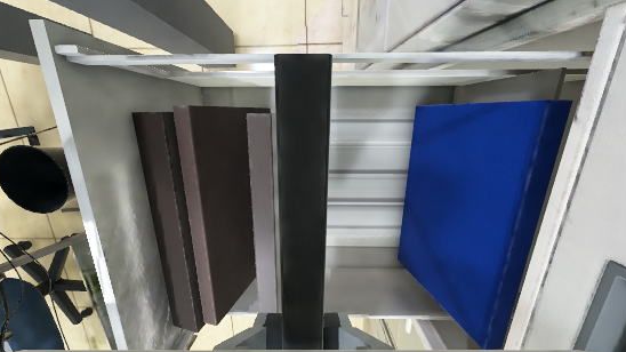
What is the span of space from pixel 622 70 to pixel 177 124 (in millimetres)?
372

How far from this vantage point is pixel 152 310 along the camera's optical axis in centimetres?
31.1

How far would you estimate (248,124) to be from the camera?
10.89 inches

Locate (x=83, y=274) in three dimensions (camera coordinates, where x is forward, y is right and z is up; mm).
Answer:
(895, -872, -377)

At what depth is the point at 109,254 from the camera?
243mm

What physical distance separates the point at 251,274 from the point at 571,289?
0.403 metres

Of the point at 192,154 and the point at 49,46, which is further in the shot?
the point at 192,154

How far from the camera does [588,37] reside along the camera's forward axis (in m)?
0.322

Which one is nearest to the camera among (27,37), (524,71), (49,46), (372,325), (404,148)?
(49,46)

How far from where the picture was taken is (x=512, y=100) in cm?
34.6

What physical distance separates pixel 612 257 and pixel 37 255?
125.9cm

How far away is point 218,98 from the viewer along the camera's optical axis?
47.4cm

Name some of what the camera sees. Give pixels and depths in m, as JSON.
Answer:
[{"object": "blue folder", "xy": [473, 196], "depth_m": 0.357}, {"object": "black bound folder", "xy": [310, 138], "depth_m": 0.073}, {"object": "open grey file drawer", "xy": [135, 289], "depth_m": 0.280}, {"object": "brown bound folder", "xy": [176, 258], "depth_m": 0.316}]

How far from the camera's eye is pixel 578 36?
0.317 m

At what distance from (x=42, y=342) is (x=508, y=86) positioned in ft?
5.275

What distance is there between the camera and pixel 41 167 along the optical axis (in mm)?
1071

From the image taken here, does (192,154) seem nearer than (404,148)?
Yes

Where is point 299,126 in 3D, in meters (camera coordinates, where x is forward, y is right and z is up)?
(0.072, -0.004, 0.014)
